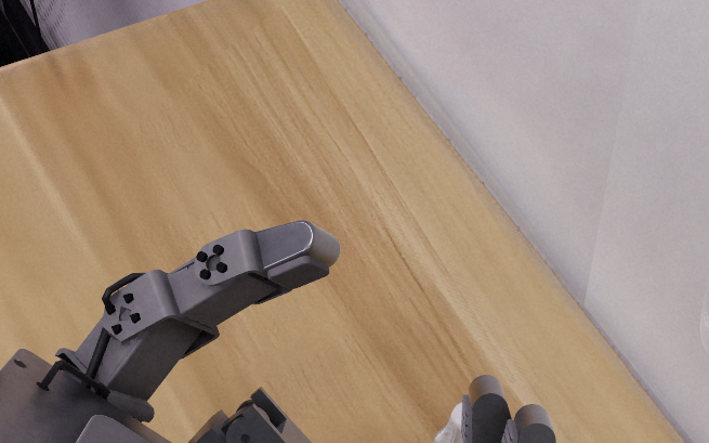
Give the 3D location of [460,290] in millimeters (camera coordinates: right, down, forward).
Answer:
(53, 35, 842)

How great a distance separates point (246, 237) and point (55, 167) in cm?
30.4

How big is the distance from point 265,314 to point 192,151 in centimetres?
12.1

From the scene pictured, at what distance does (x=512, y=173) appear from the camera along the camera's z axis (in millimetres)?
859

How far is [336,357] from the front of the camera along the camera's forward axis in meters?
0.814

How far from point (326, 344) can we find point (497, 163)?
0.136 meters

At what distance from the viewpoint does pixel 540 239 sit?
85.6 centimetres

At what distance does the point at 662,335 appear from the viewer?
0.772 meters

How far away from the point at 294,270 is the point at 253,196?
0.272 meters

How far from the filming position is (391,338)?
0.822m

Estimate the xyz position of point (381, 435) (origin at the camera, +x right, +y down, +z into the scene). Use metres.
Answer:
(0.013, 0.100, 0.783)

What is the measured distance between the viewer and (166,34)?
38.27 inches

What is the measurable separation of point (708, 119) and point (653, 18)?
48mm

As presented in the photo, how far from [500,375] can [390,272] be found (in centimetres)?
8.3

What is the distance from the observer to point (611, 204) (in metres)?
0.775

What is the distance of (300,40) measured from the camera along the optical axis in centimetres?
96.9

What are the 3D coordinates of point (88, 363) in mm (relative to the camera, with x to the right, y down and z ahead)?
(-100, 54, 640)

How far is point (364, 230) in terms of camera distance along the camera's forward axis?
0.870 m
